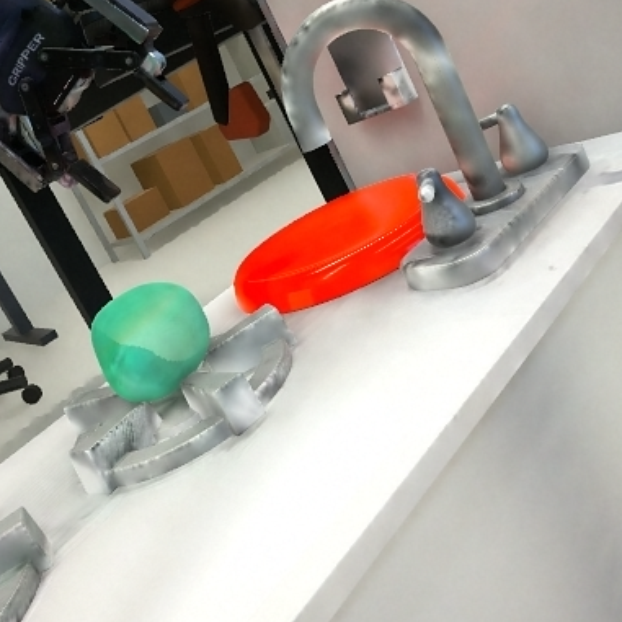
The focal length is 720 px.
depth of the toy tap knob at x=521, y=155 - 45 centimeters
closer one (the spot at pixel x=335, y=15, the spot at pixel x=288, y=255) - The spot at pixel x=335, y=15
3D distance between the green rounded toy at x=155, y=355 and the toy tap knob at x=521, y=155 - 25 centimeters
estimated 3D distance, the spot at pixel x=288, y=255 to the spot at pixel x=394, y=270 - 9 centimeters
